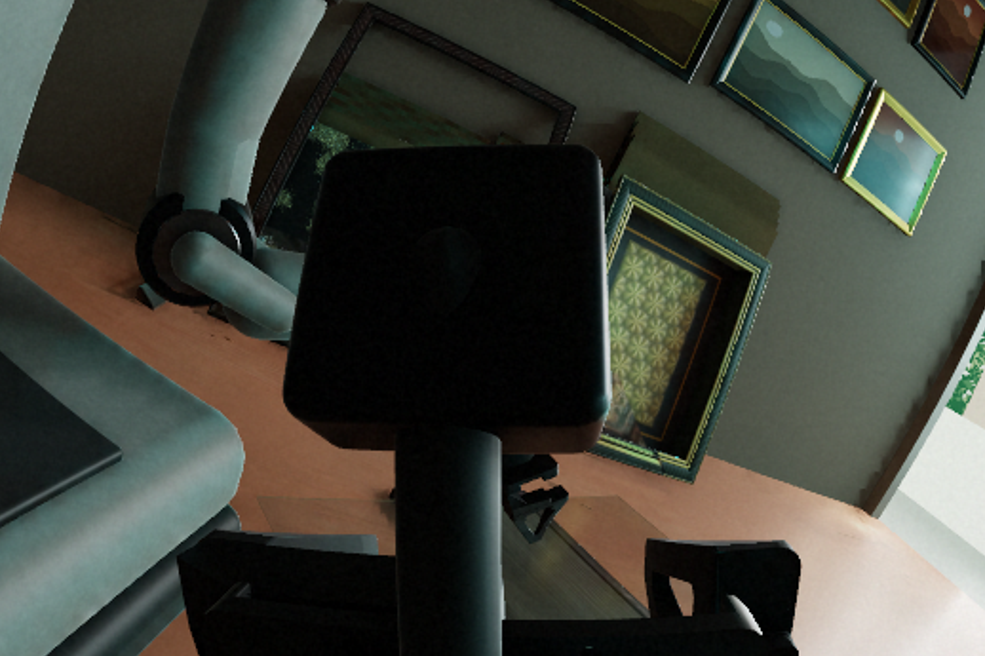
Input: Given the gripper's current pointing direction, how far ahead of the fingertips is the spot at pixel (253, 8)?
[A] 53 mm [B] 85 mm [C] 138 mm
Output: [C]
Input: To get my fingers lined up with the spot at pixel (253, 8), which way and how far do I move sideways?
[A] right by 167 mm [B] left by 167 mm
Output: [B]
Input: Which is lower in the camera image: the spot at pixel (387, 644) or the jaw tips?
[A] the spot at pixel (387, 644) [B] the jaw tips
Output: [A]
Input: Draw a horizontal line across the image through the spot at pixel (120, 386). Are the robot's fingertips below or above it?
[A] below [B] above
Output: [A]
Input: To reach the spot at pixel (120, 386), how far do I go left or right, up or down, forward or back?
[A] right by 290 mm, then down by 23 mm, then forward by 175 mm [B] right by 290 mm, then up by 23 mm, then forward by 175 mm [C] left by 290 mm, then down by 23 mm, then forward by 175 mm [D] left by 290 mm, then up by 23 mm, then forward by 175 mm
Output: [D]
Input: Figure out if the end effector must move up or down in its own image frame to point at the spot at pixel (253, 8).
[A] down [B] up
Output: [B]
